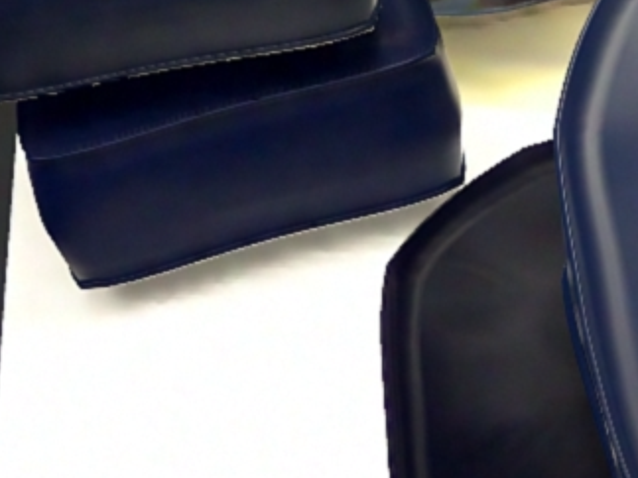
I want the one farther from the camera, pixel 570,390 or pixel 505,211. The more distant is pixel 505,211.
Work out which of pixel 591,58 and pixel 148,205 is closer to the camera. The closer one is pixel 591,58.
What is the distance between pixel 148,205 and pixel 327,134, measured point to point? I'd say 14 centimetres.
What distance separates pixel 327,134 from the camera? 141 centimetres from the camera.
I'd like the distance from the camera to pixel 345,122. I'd estimate 141 centimetres.
